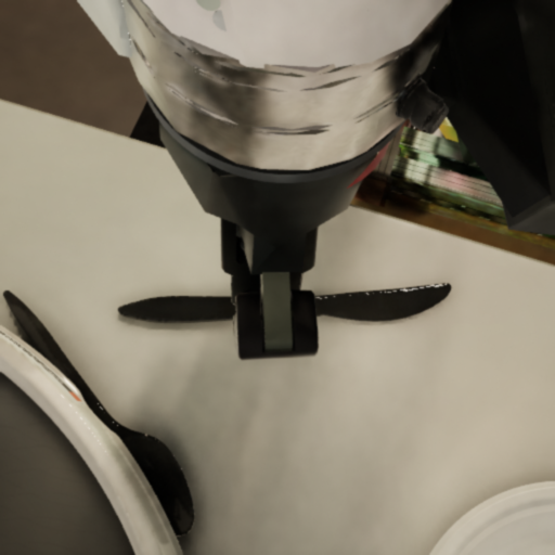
depth reading for the black spoon located at (159, 472) (inches): 17.8
camera range to the black knife located at (411, 301) (inches): 19.3
depth reading for the point at (106, 9) (inches): 10.1
est. distance the point at (289, 195) to the point at (199, 408) (inches): 7.5
distance the black spoon located at (159, 472) to the point at (189, 281) (inches): 3.7
Euclidean distance the black knife located at (411, 301) to the point at (307, 294) (inches): 6.3
further back: the point at (199, 408) or the point at (241, 189): point at (199, 408)
depth of the point at (507, 473) (inches): 18.3
